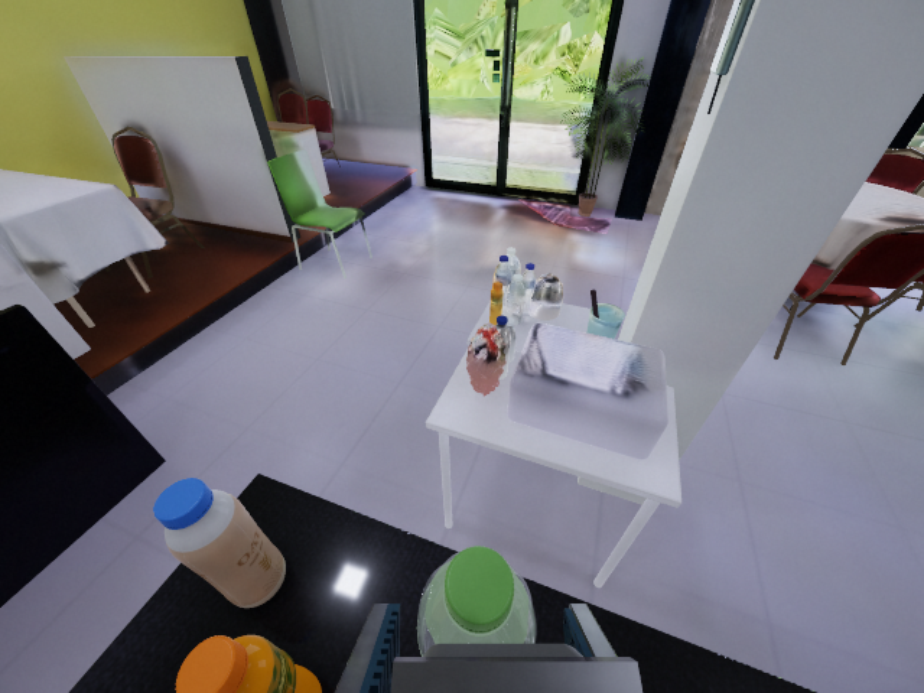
(1) Pixel (210, 685), the beige milk bottle near (237, 560): which is nearer to the fingertips?
[A] the beige milk bottle near (237, 560)
[B] pixel (210, 685)
Solution: [B] pixel (210, 685)
(2) How far left or right should I steer the arm to line up with pixel (482, 573) in centimetres?
Solution: 0.3cm right
(3) how far forward along the approach axis is pixel (230, 676) relative to the finger tips
[A] 4.2cm
[B] 7.8cm
Solution: [B] 7.8cm
(4) Up-down offset from the TCP line to pixel (230, 676), per the wrist camera?
[A] 7.0cm down
[B] 7.0cm up
Solution: [A] 7.0cm down
